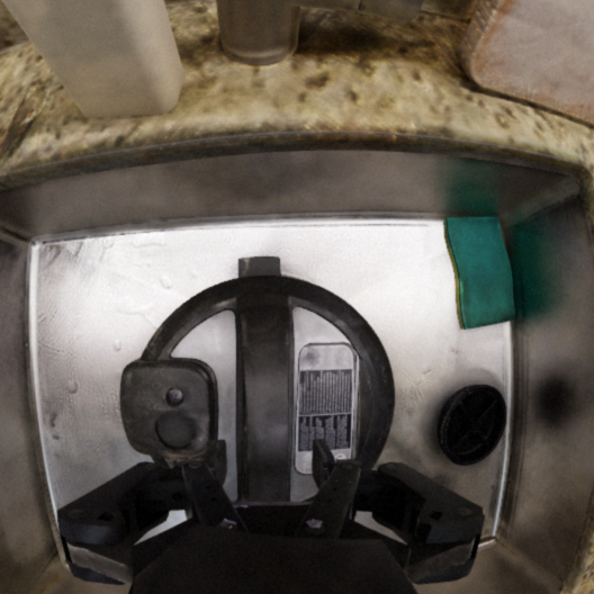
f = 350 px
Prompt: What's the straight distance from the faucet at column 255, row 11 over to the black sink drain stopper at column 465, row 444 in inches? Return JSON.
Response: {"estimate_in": 15.8}

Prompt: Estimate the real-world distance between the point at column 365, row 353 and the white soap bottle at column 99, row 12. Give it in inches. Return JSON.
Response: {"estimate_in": 11.0}

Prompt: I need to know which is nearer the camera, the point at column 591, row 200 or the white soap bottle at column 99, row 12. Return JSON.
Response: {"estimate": "white soap bottle at column 99, row 12"}

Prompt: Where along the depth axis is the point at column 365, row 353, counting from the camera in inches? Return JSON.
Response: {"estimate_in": 11.0}

